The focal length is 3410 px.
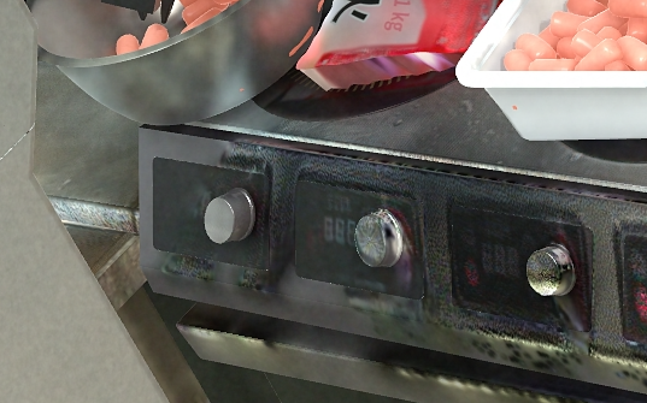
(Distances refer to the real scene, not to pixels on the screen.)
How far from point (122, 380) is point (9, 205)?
0.163 meters

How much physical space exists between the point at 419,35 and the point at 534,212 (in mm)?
213

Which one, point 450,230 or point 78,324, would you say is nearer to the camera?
point 78,324

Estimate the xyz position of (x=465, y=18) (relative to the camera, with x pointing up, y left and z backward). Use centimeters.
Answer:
(13.8, -10.7, -257.9)

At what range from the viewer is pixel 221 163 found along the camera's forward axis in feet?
8.744

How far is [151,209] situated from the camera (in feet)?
8.966

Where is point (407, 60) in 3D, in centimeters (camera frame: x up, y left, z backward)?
(10.6, -6.4, -257.6)

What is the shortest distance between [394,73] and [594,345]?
30.6 centimetres

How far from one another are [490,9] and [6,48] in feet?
1.599

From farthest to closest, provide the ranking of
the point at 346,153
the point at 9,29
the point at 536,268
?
1. the point at 346,153
2. the point at 536,268
3. the point at 9,29

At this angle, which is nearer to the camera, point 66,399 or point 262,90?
point 66,399

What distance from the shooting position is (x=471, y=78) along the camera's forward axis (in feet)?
7.878

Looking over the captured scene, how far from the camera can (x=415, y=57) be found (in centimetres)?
257.3

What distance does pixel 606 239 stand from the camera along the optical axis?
7.818 ft

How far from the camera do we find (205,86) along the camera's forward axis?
262.1cm

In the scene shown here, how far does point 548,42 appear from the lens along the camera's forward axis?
8.026ft

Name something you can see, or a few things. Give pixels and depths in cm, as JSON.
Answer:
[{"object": "stove knob", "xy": [375, 249], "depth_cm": 252.1}]

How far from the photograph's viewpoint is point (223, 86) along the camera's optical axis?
2627 millimetres
